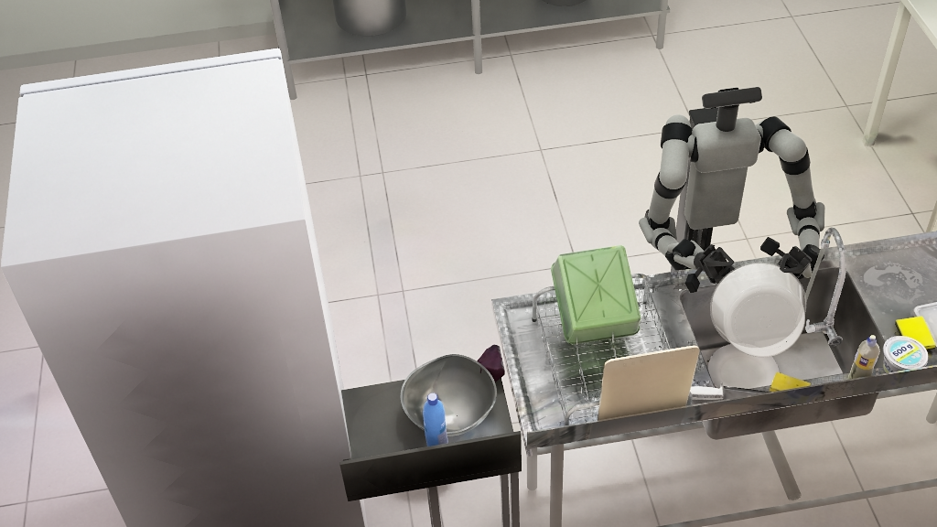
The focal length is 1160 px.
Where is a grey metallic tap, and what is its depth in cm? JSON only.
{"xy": [835, 340], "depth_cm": 312.5}
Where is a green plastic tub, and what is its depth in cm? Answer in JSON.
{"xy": [597, 307], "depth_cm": 335.9}
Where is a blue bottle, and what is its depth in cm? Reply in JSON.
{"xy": [435, 434], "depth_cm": 320.2}
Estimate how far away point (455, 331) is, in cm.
474.3
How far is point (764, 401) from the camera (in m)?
3.290
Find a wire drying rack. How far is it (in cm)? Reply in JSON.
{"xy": [572, 409], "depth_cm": 319.8}
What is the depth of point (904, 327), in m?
3.485
